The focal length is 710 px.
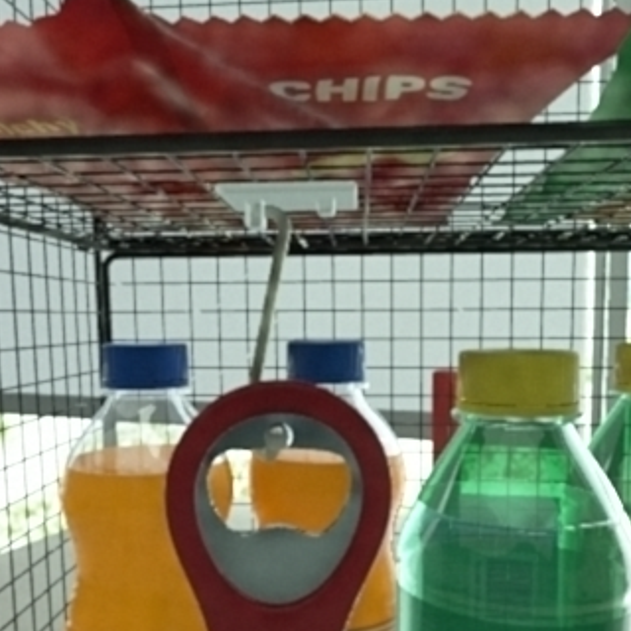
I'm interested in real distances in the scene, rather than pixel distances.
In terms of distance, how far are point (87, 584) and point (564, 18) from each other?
0.23 m

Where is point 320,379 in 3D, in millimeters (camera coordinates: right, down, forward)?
(2, 25, 266)

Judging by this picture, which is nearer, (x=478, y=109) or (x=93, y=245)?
(x=478, y=109)

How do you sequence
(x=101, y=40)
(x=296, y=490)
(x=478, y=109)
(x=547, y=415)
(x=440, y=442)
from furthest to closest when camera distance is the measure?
1. (x=440, y=442)
2. (x=296, y=490)
3. (x=547, y=415)
4. (x=478, y=109)
5. (x=101, y=40)

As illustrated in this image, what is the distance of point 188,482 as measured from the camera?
140 millimetres

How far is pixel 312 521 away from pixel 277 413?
0.401ft

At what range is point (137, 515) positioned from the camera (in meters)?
0.23

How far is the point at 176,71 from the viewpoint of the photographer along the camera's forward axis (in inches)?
4.70

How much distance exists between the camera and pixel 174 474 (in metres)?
0.14

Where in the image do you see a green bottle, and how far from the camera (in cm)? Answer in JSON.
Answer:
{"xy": [495, 549], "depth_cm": 16.5}

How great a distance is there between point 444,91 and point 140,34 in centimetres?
5.0

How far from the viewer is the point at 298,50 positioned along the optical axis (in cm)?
10.8

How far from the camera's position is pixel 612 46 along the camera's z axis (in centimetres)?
10.7

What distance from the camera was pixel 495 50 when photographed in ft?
0.35

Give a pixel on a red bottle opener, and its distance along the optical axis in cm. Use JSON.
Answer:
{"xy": [292, 578], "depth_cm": 14.4}

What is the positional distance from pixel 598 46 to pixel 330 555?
0.10 metres

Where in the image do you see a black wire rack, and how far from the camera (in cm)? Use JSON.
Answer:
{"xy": [428, 137], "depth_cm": 12.6}

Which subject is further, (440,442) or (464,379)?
(440,442)

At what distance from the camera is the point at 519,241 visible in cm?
29.7

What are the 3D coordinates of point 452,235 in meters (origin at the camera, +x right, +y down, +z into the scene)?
(0.053, -0.030, 0.281)
